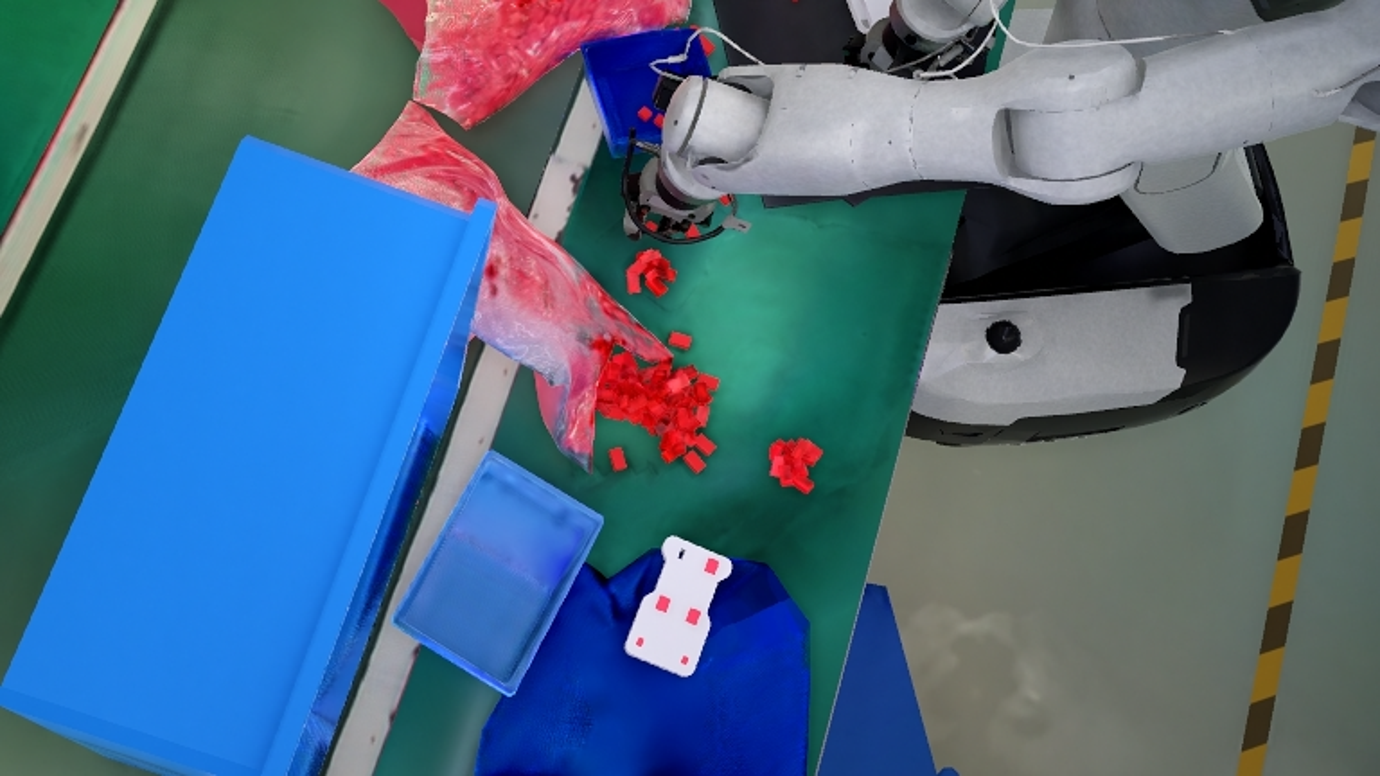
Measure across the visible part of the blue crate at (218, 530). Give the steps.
True size ≈ 42.5 cm
Opposite edges: (145, 770), (361, 176)
Apparent size = √((361 − 145)² + (770 − 176)²) = 632 px
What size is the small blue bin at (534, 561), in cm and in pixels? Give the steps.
True size ≈ 18.9 cm
Opposite edges: (449, 660), (550, 485)
Apparent size = √((550 − 449)² + (660 − 485)²) = 202 px
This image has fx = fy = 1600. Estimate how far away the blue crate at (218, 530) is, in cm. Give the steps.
Depth = focal length × true size / apparent size = 1600 × 42.5 / 632 = 107.6 cm
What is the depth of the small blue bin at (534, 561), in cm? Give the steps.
Depth = focal length × true size / apparent size = 1600 × 18.9 / 202 = 149.7 cm
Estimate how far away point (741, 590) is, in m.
1.584
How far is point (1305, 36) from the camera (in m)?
1.253
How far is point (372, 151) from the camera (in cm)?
157.1
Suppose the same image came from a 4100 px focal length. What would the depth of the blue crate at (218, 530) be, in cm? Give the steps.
Depth = focal length × true size / apparent size = 4100 × 42.5 / 632 = 275.7 cm
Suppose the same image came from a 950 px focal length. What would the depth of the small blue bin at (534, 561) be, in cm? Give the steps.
Depth = focal length × true size / apparent size = 950 × 18.9 / 202 = 88.9 cm
